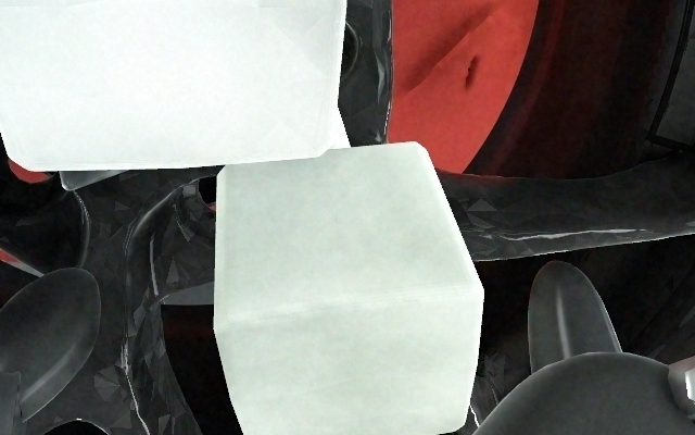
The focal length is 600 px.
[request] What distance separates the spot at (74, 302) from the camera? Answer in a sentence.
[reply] Seen from the camera, the spot at (74, 302) lies at a depth of 11.4 centimetres.
